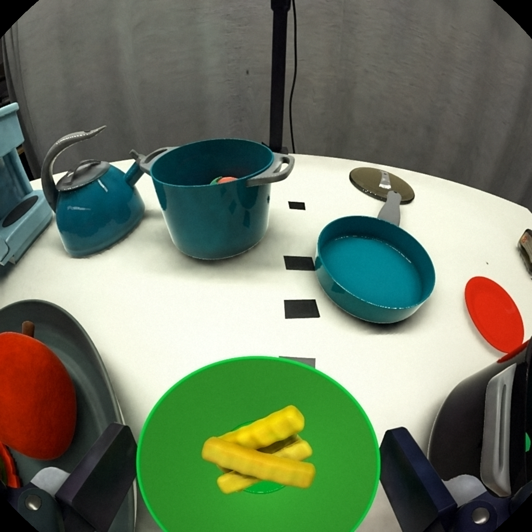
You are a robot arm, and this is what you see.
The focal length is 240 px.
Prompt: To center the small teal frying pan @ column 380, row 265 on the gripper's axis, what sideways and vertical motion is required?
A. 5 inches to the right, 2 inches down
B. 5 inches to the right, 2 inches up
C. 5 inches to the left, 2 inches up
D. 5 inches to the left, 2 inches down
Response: B

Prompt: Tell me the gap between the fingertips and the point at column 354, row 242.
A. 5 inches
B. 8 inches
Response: B

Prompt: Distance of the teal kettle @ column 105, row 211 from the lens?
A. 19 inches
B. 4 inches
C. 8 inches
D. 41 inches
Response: C

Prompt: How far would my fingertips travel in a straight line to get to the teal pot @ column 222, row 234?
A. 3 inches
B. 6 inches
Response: B

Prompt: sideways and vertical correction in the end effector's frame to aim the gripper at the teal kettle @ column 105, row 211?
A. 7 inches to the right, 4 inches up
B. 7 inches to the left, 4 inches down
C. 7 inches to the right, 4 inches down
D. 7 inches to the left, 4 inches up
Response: D

